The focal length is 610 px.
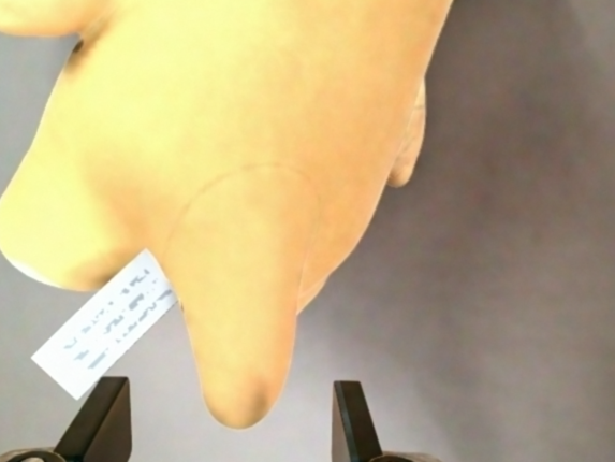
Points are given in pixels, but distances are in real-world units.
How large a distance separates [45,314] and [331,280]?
15.7 centimetres

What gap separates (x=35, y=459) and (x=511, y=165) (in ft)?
0.905

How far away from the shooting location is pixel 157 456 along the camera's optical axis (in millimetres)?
347

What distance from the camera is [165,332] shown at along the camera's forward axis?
0.333 meters

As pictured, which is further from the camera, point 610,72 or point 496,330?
point 496,330

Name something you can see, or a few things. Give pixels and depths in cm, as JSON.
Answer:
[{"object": "yellow doll", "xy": [213, 66], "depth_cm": 18.2}]

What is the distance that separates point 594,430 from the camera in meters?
0.357

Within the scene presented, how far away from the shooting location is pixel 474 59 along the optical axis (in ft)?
1.025

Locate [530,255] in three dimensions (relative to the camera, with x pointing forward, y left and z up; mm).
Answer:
(334, -119, -13)

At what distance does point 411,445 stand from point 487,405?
1.90 inches

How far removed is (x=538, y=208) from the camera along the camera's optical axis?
1.081 ft

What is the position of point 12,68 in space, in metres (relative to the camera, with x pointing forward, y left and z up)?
(0.301, 0.150, 0.083)

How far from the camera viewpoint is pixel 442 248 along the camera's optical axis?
331 millimetres

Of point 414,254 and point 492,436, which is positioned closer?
point 414,254

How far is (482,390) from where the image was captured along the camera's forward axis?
34.9 cm

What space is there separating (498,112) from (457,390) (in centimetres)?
15.3

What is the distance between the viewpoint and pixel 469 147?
12.64 inches

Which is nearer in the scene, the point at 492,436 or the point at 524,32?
the point at 524,32
